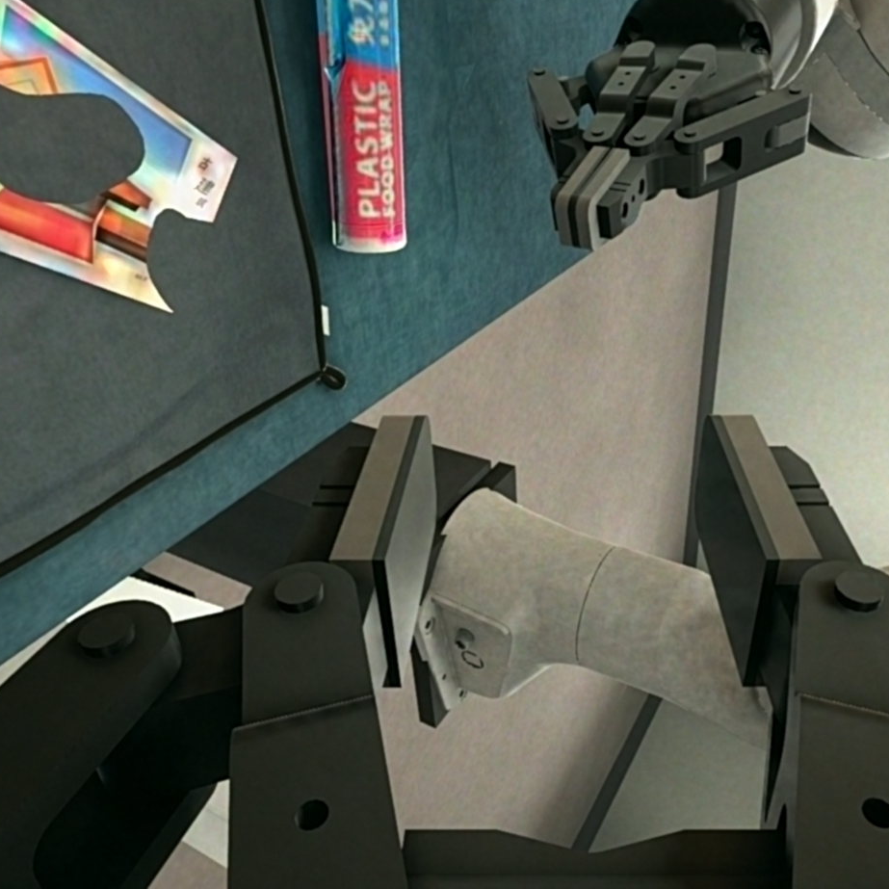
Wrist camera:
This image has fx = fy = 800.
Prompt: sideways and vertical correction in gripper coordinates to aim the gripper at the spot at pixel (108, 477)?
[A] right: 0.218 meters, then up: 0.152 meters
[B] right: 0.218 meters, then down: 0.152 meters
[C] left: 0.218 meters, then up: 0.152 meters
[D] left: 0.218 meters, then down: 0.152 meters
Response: D

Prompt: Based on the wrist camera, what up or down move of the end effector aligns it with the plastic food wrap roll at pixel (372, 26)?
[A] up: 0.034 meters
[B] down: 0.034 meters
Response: A

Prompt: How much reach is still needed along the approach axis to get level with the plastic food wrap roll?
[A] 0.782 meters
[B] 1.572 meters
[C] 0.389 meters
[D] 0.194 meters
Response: C

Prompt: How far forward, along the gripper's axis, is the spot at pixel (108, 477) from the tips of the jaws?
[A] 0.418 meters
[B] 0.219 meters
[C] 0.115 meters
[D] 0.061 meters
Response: B

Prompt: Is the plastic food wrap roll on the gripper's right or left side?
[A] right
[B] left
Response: B

